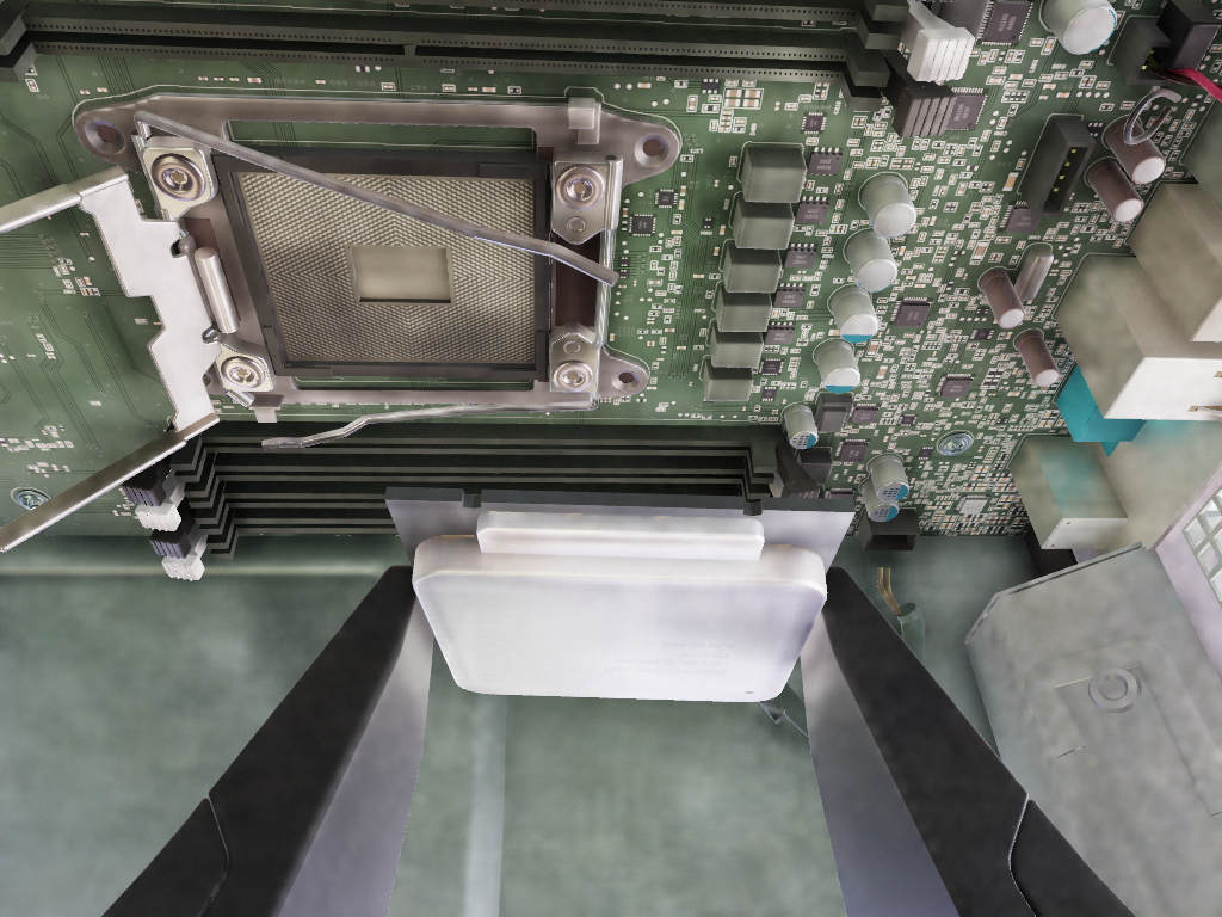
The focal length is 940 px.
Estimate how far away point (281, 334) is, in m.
0.195
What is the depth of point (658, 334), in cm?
20.1
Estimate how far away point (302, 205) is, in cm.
17.1
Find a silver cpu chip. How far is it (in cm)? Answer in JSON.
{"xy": [492, 560], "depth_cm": 9.2}
